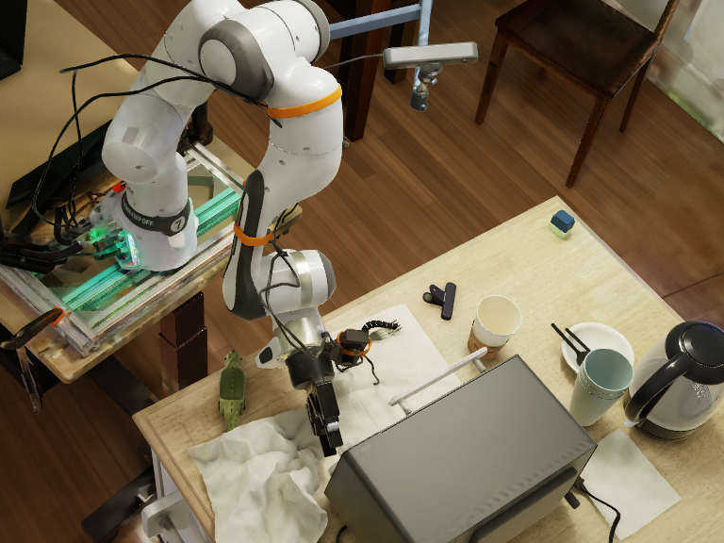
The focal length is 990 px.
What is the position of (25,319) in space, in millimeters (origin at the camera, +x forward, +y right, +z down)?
(1887, -632, 90)

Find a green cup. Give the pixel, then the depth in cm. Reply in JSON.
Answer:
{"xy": [588, 405], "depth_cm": 174.3}

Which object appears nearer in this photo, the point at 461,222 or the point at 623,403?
the point at 623,403

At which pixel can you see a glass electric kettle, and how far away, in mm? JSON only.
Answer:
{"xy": [670, 404], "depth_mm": 1723}

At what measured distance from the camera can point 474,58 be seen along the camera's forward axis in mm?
1779

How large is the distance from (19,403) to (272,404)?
1.22 metres

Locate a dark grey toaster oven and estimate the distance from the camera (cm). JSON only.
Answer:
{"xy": [472, 484], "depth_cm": 149.4}

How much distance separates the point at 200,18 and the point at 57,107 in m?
0.88

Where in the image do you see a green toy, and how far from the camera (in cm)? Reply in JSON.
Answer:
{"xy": [230, 401], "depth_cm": 171.3}

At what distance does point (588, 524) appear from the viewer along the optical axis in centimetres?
170.2

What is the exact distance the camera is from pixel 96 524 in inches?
94.85

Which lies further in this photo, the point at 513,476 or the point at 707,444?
the point at 707,444

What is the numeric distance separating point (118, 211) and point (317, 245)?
1.32 meters

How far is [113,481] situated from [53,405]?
287 millimetres

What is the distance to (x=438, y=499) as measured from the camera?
1.47m

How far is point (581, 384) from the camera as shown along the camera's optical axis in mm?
1725

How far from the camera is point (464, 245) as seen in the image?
205.7 centimetres

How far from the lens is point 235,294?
1572 mm

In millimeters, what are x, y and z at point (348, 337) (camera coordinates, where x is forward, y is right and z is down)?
(1651, -23, 111)

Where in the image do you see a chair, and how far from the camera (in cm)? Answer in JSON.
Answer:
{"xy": [582, 60], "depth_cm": 316.7}

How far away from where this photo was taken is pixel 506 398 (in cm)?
159.6
